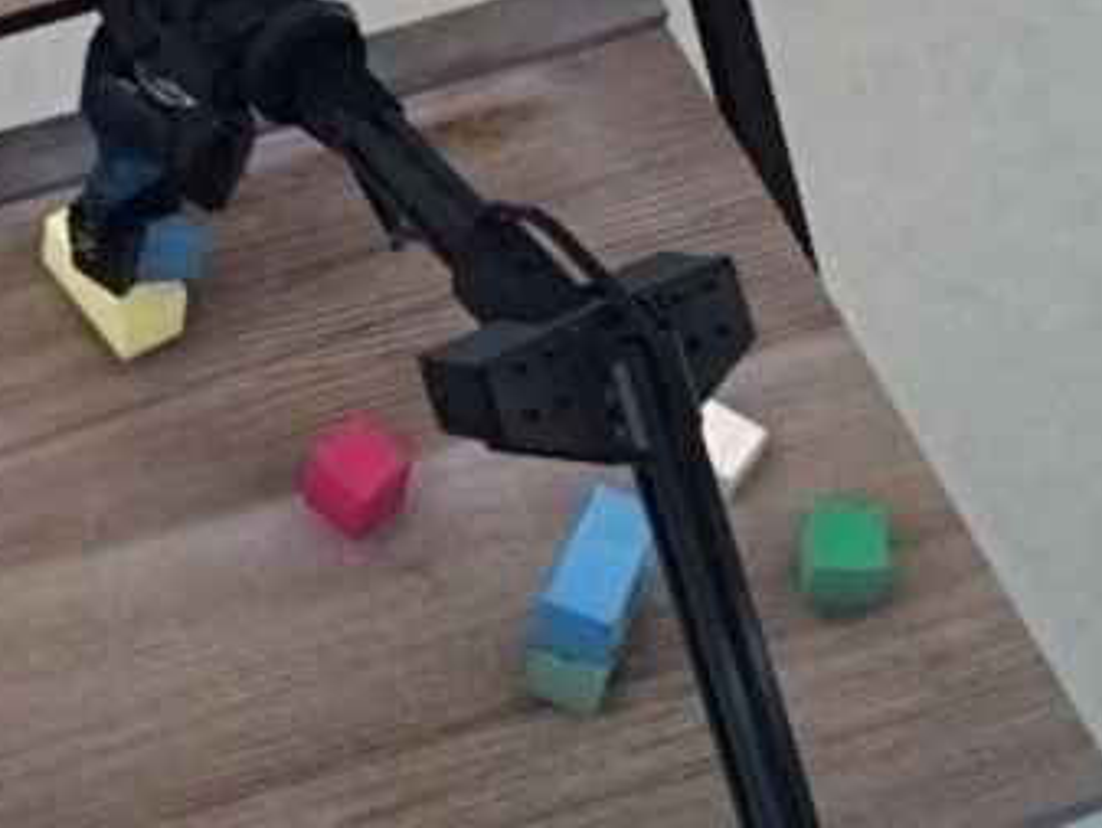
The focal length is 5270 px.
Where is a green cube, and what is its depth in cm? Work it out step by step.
Pixel: (835, 574)
Edge pixels: (840, 608), (846, 507)
Size in the image = sqrt((846 - 840)^2 + (608 - 507)^2) = 101 px
True size ≈ 4.0 cm
Distance from the camera = focal length * true size / size in the image = 5270 * 4.0 / 101 = 208.7 cm
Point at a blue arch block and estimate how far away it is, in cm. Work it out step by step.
Pixel: (567, 607)
Edge pixels: (563, 654), (634, 497)
Size in the image = sqrt((634 - 563)^2 + (654 - 497)^2) = 172 px
True size ≈ 6.7 cm
Distance from the camera = focal length * true size / size in the image = 5270 * 6.7 / 172 = 205.3 cm
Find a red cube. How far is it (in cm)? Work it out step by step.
Pixel: (364, 463)
Edge pixels: (320, 516), (392, 445)
Size in the image = sqrt((392 - 320)^2 + (516 - 445)^2) = 101 px
True size ≈ 4.1 cm
Distance from the camera = focal length * true size / size in the image = 5270 * 4.1 / 101 = 213.9 cm
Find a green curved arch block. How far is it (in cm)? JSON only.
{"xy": [573, 675], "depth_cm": 201.5}
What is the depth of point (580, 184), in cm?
220.2
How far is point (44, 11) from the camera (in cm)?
206.8
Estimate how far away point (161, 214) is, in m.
2.037
